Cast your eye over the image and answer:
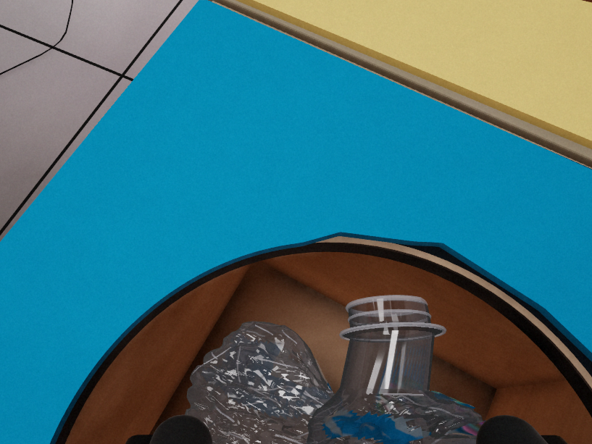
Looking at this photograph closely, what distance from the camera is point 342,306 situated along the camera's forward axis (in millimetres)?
217

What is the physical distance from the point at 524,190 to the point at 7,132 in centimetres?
121.5

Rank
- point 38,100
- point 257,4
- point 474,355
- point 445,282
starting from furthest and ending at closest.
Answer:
point 38,100, point 474,355, point 445,282, point 257,4

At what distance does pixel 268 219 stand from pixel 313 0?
45 millimetres

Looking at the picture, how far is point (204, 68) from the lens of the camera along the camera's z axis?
87 millimetres

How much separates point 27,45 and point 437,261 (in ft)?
4.383

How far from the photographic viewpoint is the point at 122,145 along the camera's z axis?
8.1 centimetres

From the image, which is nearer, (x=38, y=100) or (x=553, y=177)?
(x=553, y=177)

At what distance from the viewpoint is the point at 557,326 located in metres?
0.075

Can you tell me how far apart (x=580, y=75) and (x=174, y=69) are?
7.1cm

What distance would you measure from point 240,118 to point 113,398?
0.091 meters

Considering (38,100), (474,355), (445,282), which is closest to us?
(445,282)

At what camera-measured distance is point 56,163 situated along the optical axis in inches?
41.52

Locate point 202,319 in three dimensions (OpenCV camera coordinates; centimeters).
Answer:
(-3.5, 3.6, 18.7)

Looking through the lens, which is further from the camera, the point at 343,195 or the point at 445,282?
the point at 445,282

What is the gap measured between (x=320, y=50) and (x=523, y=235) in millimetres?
46

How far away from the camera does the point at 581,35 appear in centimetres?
9.3

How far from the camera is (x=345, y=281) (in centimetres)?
18.5

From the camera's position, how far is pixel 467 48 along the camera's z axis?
9.1cm

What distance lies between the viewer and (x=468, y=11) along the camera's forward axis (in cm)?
9.4

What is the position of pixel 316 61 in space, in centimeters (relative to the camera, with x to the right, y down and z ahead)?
(0.4, -2.8, 8.9)

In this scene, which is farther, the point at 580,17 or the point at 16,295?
the point at 580,17

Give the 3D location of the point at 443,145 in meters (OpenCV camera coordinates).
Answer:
(0.024, -0.013, 0.083)
